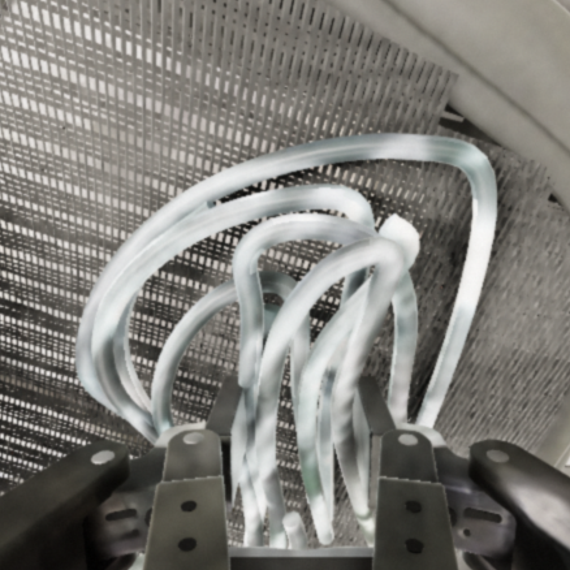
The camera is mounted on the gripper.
Q: camera to the looped grey cables at (268, 355) distance pls
A: 12.4 centimeters.
Q: From this vantage point, how far off is the black chair at (555, 320)?
A: 15.8 centimeters.
Q: depth of the spot at (106, 273)
A: 13.9 centimeters.
Q: How far is the black chair at (555, 320) away from the spot at (257, 315)?
A: 10.8 centimeters.
